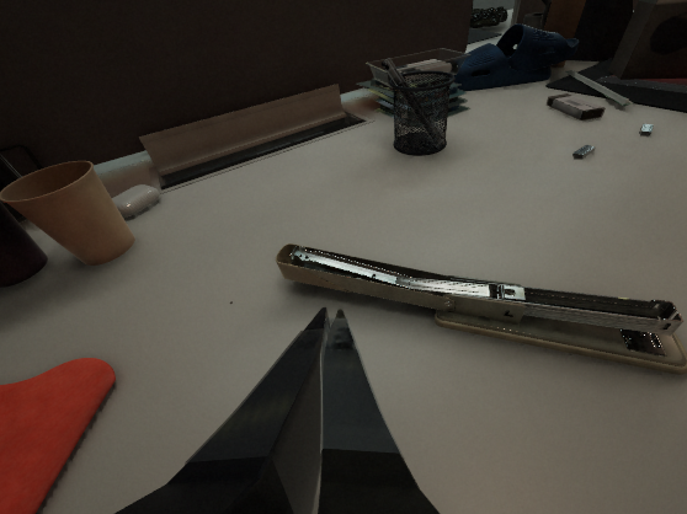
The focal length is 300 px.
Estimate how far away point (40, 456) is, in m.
0.183
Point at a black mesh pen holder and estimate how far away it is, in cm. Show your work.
Location: (415, 149)
Edge pixels: (421, 71), (426, 154)
Size in the image = √((426 - 421)² + (154 - 71)²) = 83 px
Actual size ≈ 12.8 cm
Distance = focal length × actual size / size in the image = 300 × 12.8 / 83 = 46.3 cm
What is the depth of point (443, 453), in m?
0.171
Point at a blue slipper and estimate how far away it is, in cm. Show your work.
Location: (533, 58)
Edge pixels: (497, 41), (567, 59)
Size in the image = √((567 - 497)² + (59 - 41)²) = 72 px
Actual size ≈ 15.7 cm
Distance = focal length × actual size / size in the image = 300 × 15.7 / 72 = 65.4 cm
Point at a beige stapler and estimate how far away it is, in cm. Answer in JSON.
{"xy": [606, 332], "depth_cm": 20.6}
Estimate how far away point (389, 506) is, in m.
0.045
